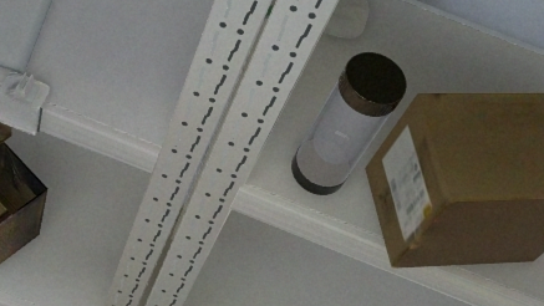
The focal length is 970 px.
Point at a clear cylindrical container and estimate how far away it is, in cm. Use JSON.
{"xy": [336, 144], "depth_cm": 106.2}
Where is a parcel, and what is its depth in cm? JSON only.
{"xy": [514, 149], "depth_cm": 103.2}
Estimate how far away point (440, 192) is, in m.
1.001
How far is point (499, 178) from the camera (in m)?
1.006
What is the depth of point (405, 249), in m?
1.077
